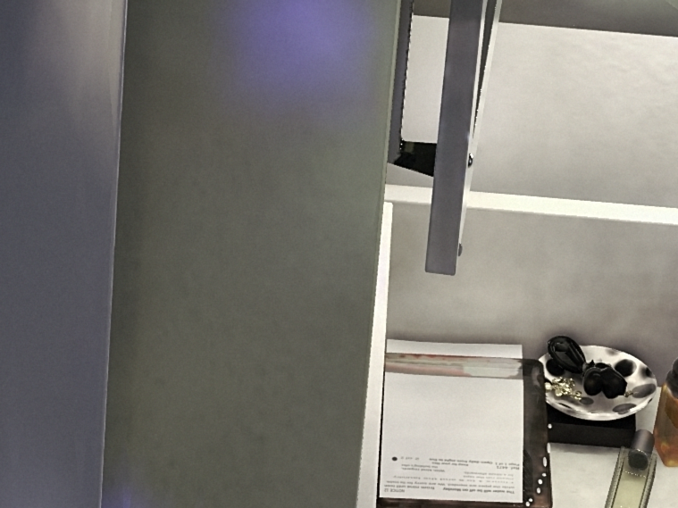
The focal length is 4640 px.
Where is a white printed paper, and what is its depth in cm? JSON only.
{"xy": [456, 437], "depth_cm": 347.2}
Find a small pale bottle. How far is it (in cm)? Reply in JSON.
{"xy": [625, 479], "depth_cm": 352.9}
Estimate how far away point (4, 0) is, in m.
2.663
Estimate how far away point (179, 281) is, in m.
2.784
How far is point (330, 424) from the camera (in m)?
2.842
